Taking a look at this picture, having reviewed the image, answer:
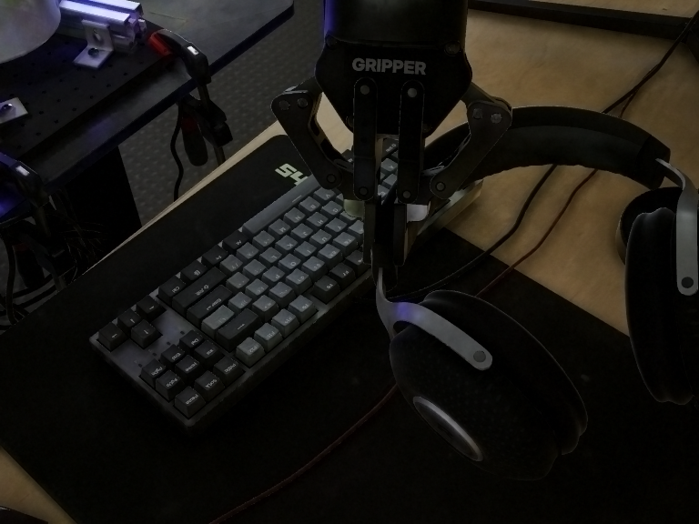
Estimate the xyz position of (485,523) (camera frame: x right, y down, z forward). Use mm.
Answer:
(97, 187, 630)

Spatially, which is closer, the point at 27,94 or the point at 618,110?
the point at 618,110

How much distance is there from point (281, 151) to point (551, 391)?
52.9 cm

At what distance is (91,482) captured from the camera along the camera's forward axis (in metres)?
0.659

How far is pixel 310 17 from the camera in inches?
93.53

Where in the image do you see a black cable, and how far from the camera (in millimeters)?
(497,246), 795 millimeters

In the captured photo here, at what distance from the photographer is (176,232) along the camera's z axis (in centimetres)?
82.4

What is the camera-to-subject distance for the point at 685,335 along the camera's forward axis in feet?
1.472

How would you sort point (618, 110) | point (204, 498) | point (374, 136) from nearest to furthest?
1. point (374, 136)
2. point (204, 498)
3. point (618, 110)

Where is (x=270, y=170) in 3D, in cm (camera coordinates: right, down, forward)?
(-7.8, -9.1, 87.5)

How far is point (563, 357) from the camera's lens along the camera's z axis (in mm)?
721

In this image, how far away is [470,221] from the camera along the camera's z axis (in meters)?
0.828

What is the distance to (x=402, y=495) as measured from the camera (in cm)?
64.6

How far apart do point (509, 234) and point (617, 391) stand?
0.179 meters

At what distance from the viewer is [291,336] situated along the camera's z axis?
70.8cm

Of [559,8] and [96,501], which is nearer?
[96,501]

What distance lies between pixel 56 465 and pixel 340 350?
9.34 inches

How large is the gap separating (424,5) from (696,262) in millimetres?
187
